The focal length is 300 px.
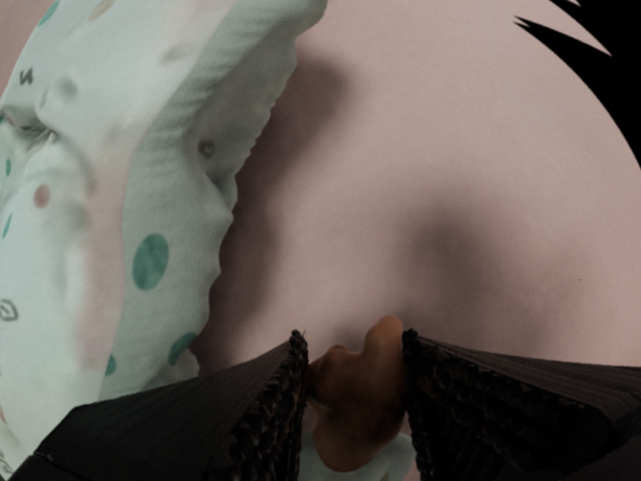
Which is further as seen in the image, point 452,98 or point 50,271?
point 452,98

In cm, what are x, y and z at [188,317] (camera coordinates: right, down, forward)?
(-4.0, 2.3, 8.4)

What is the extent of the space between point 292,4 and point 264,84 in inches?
1.04

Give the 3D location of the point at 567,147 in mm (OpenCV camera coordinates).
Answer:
(148, -55, 135)

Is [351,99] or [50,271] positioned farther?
[351,99]

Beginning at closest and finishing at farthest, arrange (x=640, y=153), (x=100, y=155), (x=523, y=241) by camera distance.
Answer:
(x=640, y=153) < (x=100, y=155) < (x=523, y=241)

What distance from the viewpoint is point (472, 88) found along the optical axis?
138mm

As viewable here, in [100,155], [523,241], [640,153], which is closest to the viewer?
[640,153]

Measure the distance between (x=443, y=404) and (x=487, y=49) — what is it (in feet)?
0.608

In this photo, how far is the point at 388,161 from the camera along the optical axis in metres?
0.141

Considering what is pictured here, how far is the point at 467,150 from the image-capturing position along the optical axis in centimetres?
13.8

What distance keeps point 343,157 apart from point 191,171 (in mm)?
82

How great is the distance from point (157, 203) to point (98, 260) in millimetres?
23

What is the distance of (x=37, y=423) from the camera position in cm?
6.3

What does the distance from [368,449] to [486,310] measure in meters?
0.099

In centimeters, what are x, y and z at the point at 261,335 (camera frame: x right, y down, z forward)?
(-2.9, 4.7, 14.4)

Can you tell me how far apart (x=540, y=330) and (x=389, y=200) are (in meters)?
0.116

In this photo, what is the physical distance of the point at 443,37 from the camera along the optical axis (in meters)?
0.139

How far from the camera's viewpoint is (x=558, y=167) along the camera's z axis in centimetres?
13.5

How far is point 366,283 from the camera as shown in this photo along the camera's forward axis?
0.142 m

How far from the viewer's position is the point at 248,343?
0.475 ft

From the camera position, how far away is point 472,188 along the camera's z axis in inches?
5.43

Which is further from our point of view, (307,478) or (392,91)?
(392,91)
